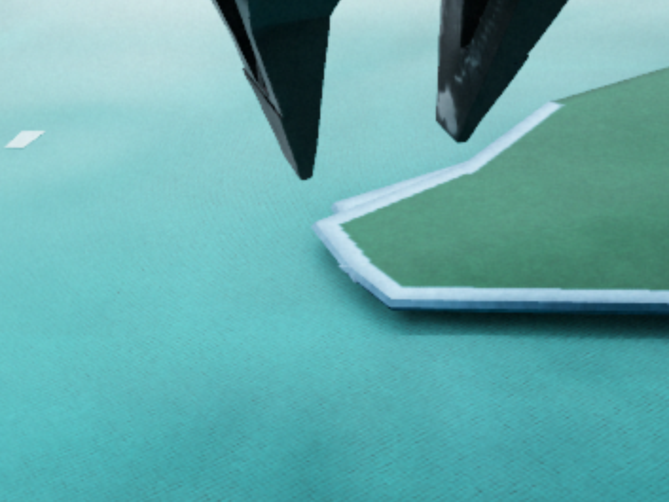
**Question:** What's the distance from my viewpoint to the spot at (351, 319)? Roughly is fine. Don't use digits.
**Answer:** twenty-nine centimetres

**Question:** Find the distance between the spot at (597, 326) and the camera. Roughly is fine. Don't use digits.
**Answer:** twenty-eight centimetres

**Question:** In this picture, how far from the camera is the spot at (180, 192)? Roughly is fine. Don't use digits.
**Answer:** thirty-six centimetres

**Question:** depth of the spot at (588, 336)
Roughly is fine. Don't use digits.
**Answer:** twenty-eight centimetres

